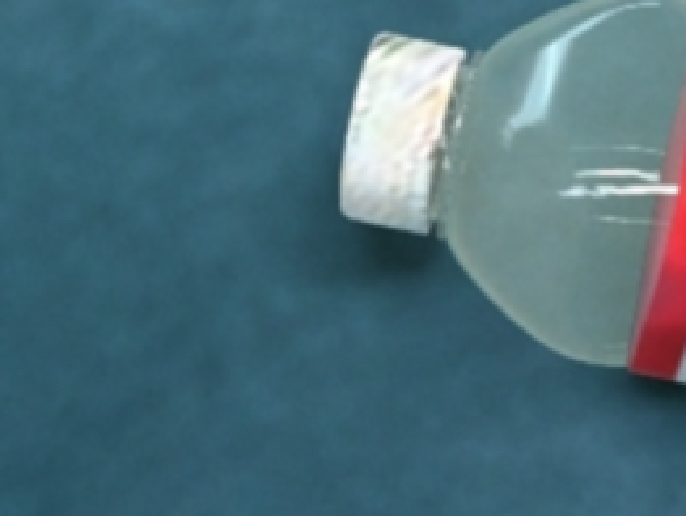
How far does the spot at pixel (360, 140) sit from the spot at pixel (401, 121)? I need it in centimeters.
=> about 0.9 cm
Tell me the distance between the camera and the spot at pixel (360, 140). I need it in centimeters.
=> about 31.4 cm
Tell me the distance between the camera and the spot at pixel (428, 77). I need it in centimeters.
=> about 31.5 cm
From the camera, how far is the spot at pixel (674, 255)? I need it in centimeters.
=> about 29.1 cm
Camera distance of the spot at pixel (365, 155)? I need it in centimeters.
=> about 31.5 cm
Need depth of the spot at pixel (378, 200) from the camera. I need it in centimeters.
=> about 32.0 cm
